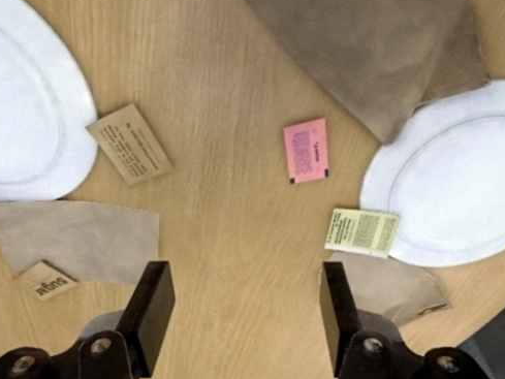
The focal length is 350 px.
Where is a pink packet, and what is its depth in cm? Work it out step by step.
Position in the image: (313, 136)
Opposite edges: (287, 153), (327, 148)
Size in pixels = √((327 − 287)² + (153 − 148)²) = 40 px
Physical size ≈ 3.3 cm
Depth = focal length × physical size / size in pixels = 350 × 3.3 / 40 = 28.9 cm
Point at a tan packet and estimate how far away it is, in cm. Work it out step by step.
Position in the image: (126, 149)
Opposite edges: (108, 114), (148, 177)
Size in pixels = √((148 − 108)² + (177 − 114)²) = 75 px
Physical size ≈ 5.9 cm
Depth = focal length × physical size / size in pixels = 350 × 5.9 / 75 = 27.5 cm
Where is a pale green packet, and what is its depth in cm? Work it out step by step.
Position in the image: (369, 237)
Opposite edges: (329, 226), (394, 237)
Size in pixels = √((394 − 329)² + (237 − 226)²) = 66 px
Physical size ≈ 6.3 cm
Depth = focal length × physical size / size in pixels = 350 × 6.3 / 66 = 33.4 cm
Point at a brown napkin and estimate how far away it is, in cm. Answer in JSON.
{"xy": [25, 226], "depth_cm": 34.4}
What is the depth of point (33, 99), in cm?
26.4
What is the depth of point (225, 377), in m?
0.516
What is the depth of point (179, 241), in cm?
36.0
